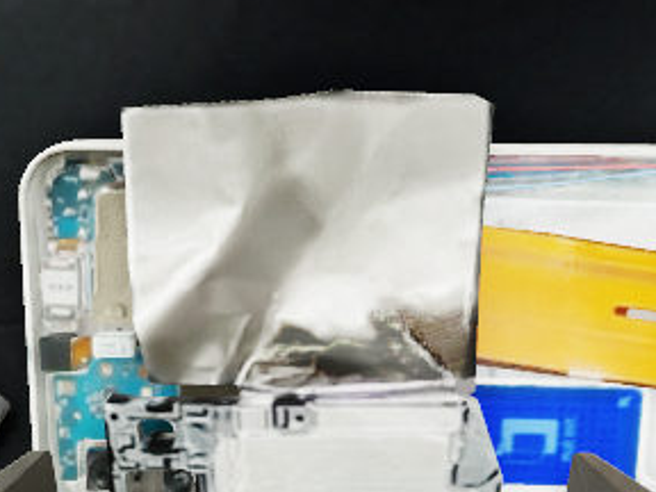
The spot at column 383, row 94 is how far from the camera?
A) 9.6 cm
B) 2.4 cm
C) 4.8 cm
A
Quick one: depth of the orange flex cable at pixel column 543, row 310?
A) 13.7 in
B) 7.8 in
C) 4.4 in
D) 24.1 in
C
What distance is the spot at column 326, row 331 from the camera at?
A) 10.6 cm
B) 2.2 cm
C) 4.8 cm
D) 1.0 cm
A
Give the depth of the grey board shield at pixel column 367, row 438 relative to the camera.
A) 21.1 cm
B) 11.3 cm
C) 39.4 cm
B
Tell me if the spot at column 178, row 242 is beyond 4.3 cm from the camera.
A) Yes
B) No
A
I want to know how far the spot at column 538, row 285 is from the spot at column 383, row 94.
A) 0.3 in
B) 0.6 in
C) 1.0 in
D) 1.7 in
D
